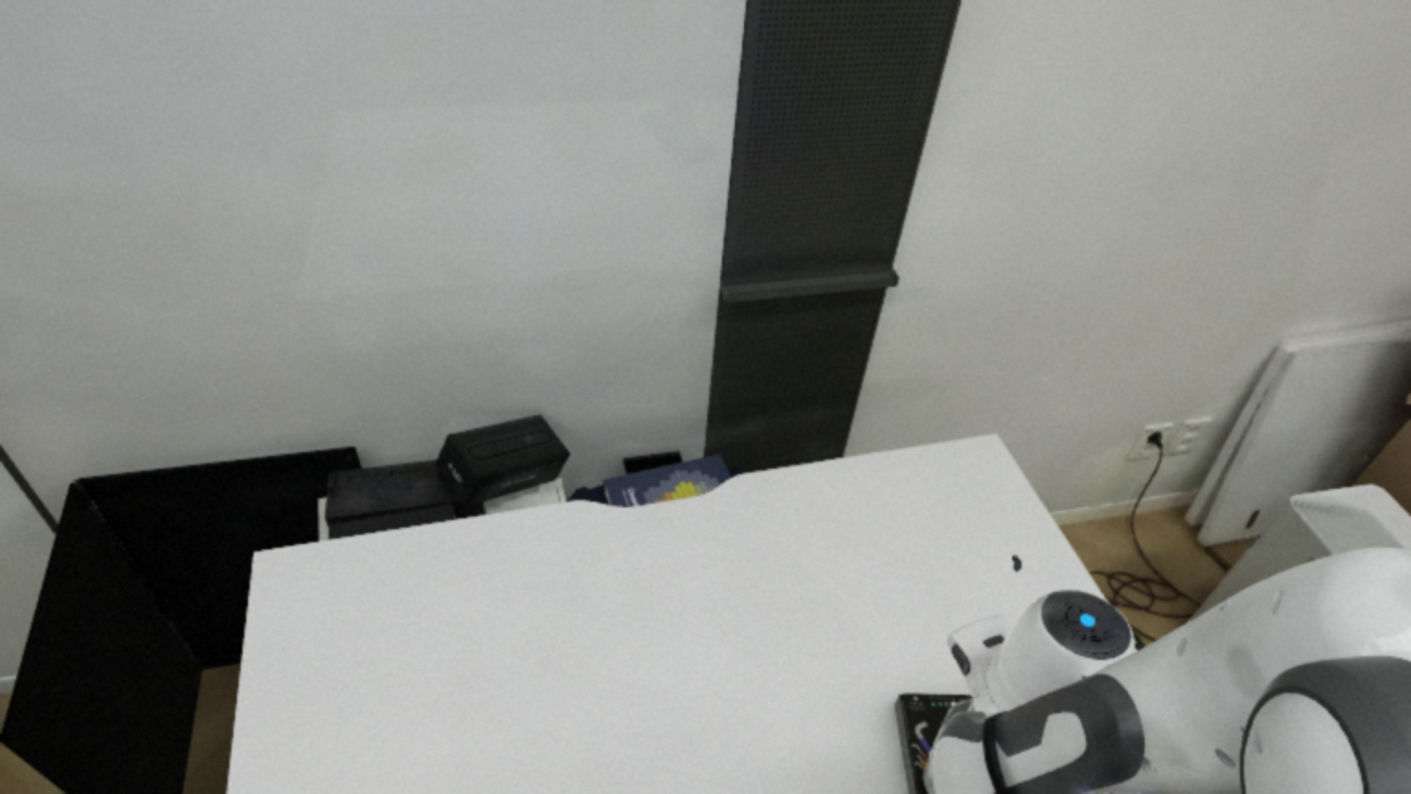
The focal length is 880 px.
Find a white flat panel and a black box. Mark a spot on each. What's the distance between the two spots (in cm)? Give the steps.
White flat panel: pixel (1231, 443), depth ~ 218.3 cm
Black box: pixel (478, 462), depth ~ 146.4 cm
Difference across the image ~ 167.8 cm
Depth difference = 218.3 - 146.4 = 71.9 cm
Straight-line distance = sqrt(difference across the image**2 + depth difference**2) = sqrt(167.8**2 + 71.9**2) = 182.6 cm
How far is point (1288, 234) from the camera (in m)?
1.759
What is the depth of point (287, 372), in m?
1.432
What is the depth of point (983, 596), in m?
1.296
